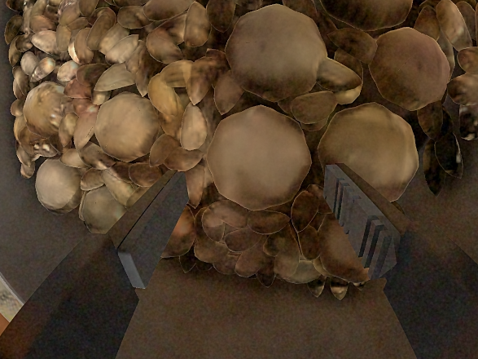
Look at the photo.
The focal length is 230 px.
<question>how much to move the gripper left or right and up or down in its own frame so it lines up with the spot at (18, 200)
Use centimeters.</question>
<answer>It's 19.2 centimeters left and 3.0 centimeters down in the gripper's frame.</answer>
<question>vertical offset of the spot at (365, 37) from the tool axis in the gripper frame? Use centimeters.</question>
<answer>Move 5.5 centimeters up.</answer>
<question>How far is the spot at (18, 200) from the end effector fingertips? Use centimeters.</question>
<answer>My estimate: 19.7 centimeters.</answer>
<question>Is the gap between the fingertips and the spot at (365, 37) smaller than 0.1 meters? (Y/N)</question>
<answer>Y.</answer>
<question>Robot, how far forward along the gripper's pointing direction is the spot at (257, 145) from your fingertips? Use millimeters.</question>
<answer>Around 15 millimeters forward.</answer>
